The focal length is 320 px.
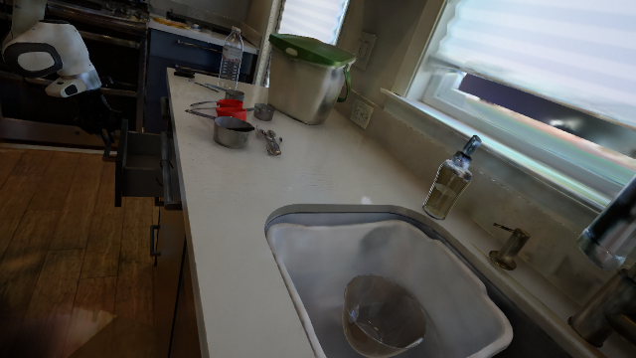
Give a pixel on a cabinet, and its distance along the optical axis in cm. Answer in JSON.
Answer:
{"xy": [179, 345], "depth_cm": 60.6}

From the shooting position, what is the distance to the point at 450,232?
65.9 centimetres

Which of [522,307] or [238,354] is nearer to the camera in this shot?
[238,354]

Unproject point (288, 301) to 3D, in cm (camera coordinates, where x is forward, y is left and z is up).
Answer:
(37.6, 3.5, -14.6)

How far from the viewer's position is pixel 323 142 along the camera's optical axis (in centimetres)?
90.9

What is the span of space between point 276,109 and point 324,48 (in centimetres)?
24.6

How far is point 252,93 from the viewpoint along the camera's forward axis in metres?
1.141

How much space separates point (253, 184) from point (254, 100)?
56.3cm

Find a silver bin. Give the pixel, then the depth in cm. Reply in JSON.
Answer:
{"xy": [295, 81], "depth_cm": 95.8}

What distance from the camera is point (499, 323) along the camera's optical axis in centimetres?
51.6

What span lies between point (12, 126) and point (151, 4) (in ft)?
4.121

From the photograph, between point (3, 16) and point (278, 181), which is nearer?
point (278, 181)

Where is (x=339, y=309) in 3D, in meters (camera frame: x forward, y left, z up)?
(0.679, -0.046, -0.281)

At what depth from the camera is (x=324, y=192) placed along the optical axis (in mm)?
645

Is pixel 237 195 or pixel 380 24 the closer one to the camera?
pixel 237 195

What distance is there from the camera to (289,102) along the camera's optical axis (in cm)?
99.8

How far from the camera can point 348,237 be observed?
644 millimetres

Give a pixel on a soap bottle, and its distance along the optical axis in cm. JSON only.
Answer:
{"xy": [456, 177], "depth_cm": 64.0}

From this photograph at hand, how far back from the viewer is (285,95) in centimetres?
100.0

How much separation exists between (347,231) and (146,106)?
2.054m

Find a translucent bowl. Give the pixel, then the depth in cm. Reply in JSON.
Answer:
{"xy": [388, 312], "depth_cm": 66.5}
